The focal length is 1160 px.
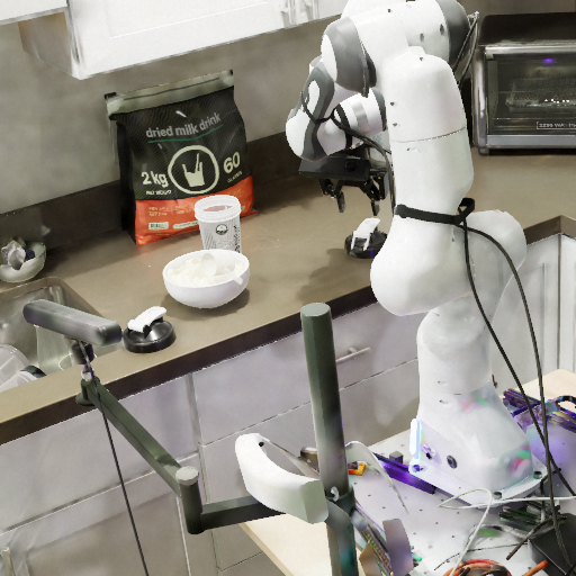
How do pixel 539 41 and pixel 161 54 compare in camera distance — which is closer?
pixel 161 54

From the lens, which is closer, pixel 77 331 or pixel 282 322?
pixel 77 331

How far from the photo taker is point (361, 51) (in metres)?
1.625

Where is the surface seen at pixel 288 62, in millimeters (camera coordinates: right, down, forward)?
(1, -528, 2728)

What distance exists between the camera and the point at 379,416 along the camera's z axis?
7.814 ft

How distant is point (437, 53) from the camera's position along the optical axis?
65.15 inches

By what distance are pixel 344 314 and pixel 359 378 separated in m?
0.160

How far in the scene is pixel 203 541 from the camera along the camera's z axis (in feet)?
7.366

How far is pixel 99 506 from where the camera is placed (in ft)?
6.859

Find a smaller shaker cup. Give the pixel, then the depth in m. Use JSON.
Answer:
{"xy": [226, 213], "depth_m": 2.299}

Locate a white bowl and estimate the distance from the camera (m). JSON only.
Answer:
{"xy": [228, 289], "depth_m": 2.164}

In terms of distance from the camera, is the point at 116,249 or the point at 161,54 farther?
the point at 116,249

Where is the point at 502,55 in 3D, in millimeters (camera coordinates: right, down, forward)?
(490, -532, 2665)

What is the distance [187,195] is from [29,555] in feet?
2.766

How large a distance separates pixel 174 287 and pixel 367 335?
1.304 feet

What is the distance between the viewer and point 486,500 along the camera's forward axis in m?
1.714

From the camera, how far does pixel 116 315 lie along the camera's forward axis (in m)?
2.229

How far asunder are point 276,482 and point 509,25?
1775 mm

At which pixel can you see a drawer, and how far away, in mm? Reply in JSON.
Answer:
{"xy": [270, 392], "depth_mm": 2209}

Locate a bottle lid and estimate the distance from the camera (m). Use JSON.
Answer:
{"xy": [150, 329], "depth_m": 2.087}

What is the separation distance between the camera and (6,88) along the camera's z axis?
2397 millimetres
